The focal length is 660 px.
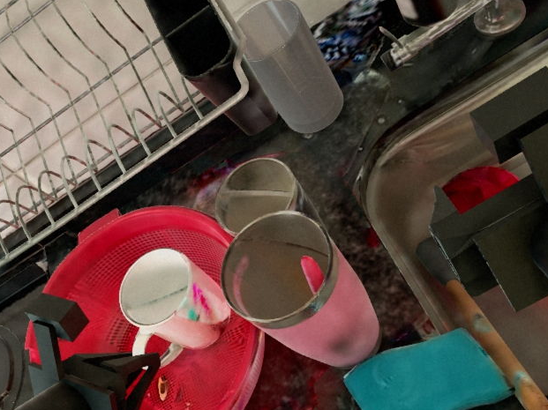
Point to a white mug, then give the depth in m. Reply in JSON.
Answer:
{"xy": [154, 294], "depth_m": 0.672}

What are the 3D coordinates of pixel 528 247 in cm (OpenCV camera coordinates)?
(14.4, 2.5, 39.5)

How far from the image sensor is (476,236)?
1.279ft

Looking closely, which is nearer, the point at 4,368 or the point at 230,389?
the point at 230,389

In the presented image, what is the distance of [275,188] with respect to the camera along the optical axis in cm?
66.1

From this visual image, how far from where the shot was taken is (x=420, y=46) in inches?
27.58

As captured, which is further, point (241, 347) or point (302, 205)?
point (241, 347)

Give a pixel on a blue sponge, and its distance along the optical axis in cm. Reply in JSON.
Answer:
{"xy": [452, 365], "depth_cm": 55.8}

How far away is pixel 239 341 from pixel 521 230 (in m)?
0.35

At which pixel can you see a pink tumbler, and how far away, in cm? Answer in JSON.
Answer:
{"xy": [247, 286], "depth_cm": 54.2}

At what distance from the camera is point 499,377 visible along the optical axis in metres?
0.54

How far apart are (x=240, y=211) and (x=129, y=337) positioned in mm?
204

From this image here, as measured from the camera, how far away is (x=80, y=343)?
2.290 feet

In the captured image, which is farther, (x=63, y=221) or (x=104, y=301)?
(x=104, y=301)

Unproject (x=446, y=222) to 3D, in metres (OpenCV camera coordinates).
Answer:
(0.103, 0.011, 0.411)

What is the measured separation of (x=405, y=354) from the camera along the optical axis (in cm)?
57.8

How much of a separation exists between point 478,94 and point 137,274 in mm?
406

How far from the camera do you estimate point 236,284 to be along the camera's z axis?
52.8 centimetres

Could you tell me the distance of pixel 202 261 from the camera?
707 mm

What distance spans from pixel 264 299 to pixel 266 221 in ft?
0.24
